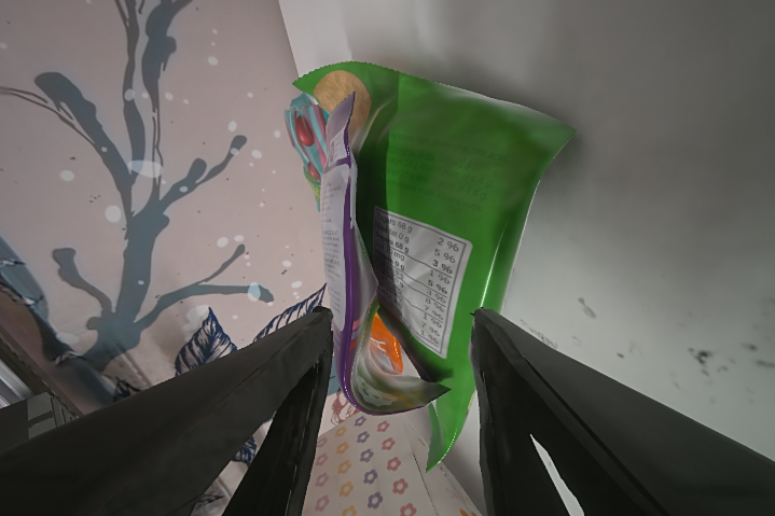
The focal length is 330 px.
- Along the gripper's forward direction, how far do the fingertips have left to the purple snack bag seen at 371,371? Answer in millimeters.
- The gripper's remaining advance to be level with the purple snack bag seen at 371,371 is 58 mm.
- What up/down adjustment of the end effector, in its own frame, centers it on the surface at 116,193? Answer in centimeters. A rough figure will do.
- The gripper's vertical error to the surface at 116,193, expressed in its own frame, is 4 cm down.
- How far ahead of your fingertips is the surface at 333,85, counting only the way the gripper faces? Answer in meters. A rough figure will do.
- Along where the gripper points, the separation between its tips and the surface at 333,85 is 0.12 m.
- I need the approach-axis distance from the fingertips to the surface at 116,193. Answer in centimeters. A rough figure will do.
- Depth-wise, along the approach, the surface at 116,193 lies in front of the fingers by 29 cm.
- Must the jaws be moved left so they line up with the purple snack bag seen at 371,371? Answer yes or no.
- yes
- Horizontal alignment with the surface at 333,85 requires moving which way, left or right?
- With the gripper as reference, the surface at 333,85 sits to the left.
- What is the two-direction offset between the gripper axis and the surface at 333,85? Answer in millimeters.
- In the end effector's frame, pointing the fingers straight at the surface at 333,85 calls for a shift of 35 mm left and 64 mm up.
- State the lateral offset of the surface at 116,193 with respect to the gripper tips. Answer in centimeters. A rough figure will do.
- The side offset from the fingertips to the surface at 116,193 works out to 32 cm left.
